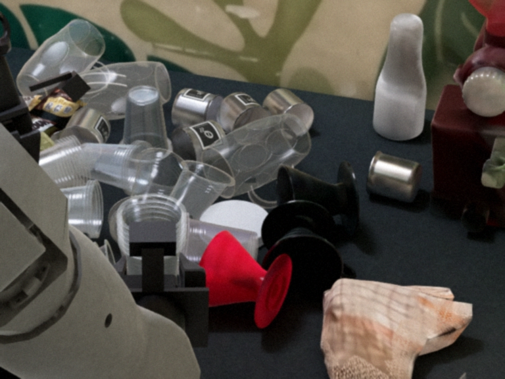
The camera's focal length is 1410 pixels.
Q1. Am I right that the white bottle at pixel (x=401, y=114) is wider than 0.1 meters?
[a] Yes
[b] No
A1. [b]

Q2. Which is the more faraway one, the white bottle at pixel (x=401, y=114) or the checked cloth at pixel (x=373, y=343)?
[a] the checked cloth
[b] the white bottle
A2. [b]

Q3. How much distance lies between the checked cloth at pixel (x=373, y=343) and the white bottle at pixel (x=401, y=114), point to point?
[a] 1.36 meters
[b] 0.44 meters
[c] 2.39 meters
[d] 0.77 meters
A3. [b]

